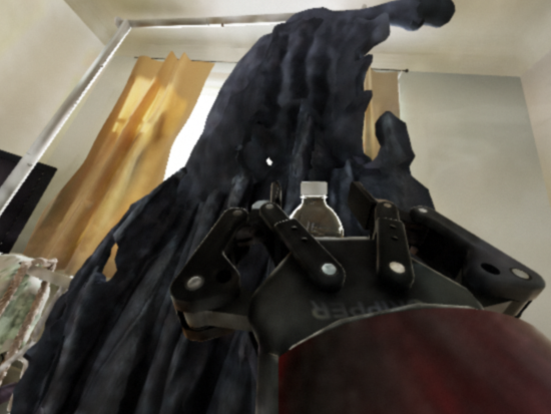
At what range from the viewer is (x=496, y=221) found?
3.658 ft

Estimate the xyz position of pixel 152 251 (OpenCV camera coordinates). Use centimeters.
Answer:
(-20.6, 7.2, 36.4)

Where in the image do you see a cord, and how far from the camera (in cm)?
(5, 299), 39.0 cm

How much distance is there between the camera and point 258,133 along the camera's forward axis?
1.191ft

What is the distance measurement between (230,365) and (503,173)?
1.759 meters

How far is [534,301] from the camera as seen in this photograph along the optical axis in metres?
0.997

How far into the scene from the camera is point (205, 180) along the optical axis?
1.432 feet

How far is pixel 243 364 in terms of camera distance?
0.827ft

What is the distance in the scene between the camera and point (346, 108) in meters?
0.289

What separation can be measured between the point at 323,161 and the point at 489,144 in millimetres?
1651

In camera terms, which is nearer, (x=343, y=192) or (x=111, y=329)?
(x=343, y=192)

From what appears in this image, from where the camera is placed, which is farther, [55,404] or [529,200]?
[529,200]

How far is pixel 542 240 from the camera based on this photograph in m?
1.057

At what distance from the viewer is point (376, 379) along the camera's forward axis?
0.111 feet

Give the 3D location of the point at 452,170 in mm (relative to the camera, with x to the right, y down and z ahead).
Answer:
(1118, -235, 1225)

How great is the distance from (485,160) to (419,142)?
0.394m

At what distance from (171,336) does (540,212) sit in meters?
1.831

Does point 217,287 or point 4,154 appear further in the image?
point 4,154
